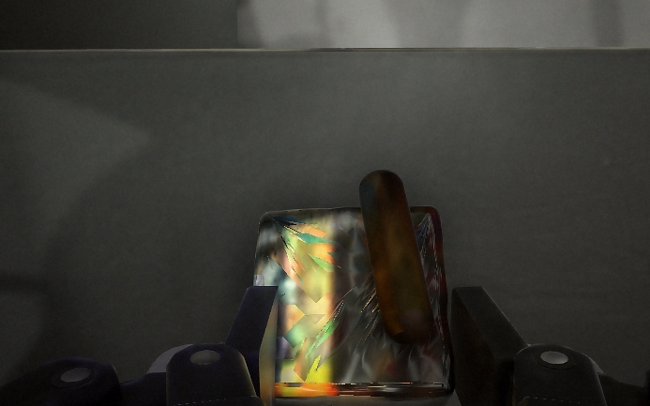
Question: Report the depth difference of the spot at column 560, row 320 with respect to the spot at column 420, row 213. Give it in millimetres.
Answer: 34

Question: Camera-to-spot at column 608, row 194 range? Give it in millimetres.
Answer: 179

Question: Distance of the spot at column 385, row 201 from the lens? Give it in millimetres.
Answer: 145

Question: How much further from the camera does the spot at column 445, row 12 appear to be than the spot at column 575, row 112? Give it in millimetres.
Answer: 811

Question: is the camera less than 1000 millimeters away from the spot at column 129, row 14
Answer: Yes

Question: Give an estimate of the distance between the spot at column 575, row 112 and the spot at column 445, row 12. Give it in millimetres.
Answer: 860

Question: Work out how far the spot at column 420, row 213 is from the spot at column 560, row 320. Give it in millimetres.
Answer: 64

